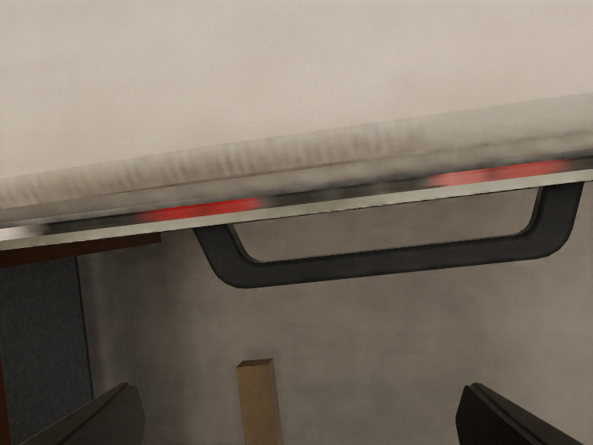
**Question:** distance camera pixel [217, 239]
**Answer:** 21.6 cm, roughly.

**Question:** Pick the farther one: pixel [84, 437] or pixel [359, 232].
**Answer:** It would be pixel [359, 232].

**Question:** Estimate depth: pixel [575, 314].
**Answer:** About 58.0 cm from the camera.

**Question:** How far into the scene is pixel [503, 258], counting from the camera?
**Answer:** Approximately 20.3 cm.

**Question:** Can you tell how far pixel [572, 374] is from the camera?
**Answer:** It's 58.2 cm away.

**Question:** What depth would a depth sensor at the camera report for pixel [283, 427]?
**Answer:** Its depth is about 62.3 cm.

